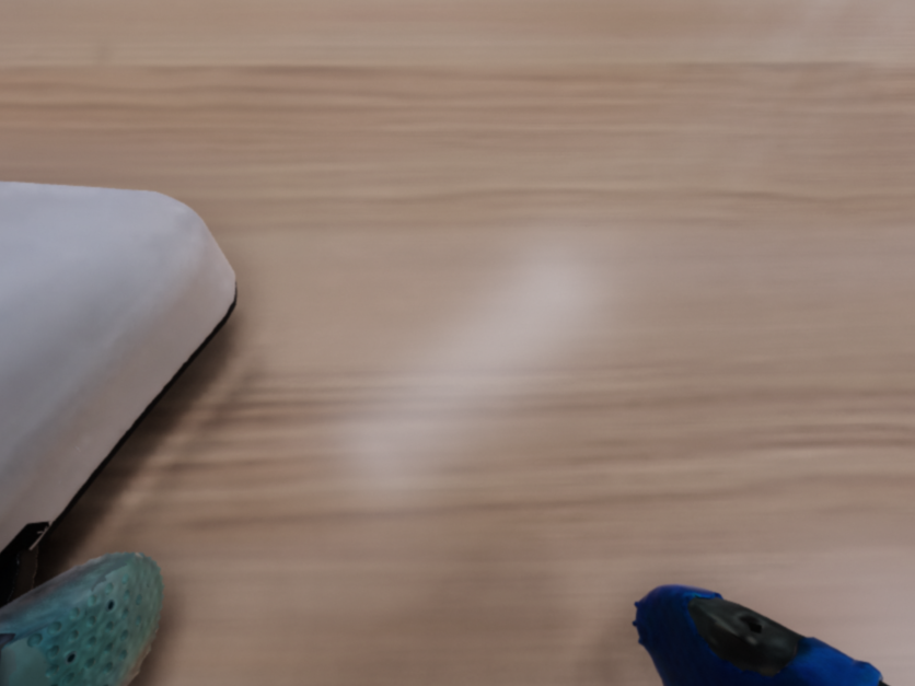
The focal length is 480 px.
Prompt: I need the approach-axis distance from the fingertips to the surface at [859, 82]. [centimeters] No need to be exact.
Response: 14 centimeters.

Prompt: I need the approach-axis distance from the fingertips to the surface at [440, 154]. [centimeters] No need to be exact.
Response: 10 centimeters.

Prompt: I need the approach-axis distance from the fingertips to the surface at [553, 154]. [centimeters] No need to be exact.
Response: 11 centimeters.

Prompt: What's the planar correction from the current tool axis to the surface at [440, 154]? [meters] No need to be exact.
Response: You'd move 0.02 meters right and 0.08 meters up.

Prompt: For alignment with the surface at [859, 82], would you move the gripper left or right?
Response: Right for the surface at [859, 82].

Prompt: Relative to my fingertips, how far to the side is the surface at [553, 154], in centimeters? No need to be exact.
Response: Looks like 6 centimeters right.

